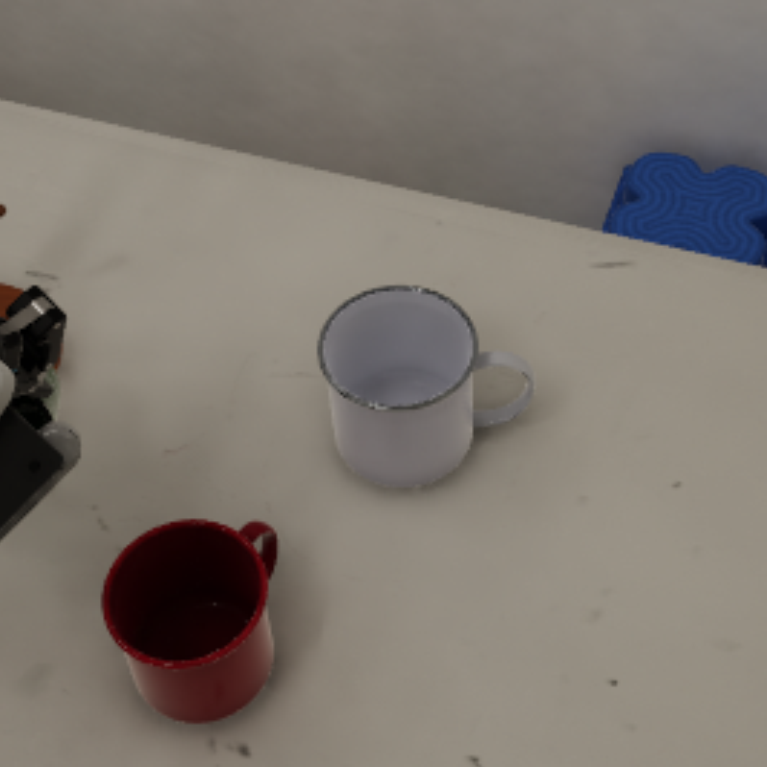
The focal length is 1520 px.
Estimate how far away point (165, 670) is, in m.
0.896
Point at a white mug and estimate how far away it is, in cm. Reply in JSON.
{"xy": [393, 364], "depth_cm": 110.8}
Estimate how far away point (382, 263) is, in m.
1.205
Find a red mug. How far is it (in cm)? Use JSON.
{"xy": [209, 647], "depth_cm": 98.1}
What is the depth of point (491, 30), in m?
1.330
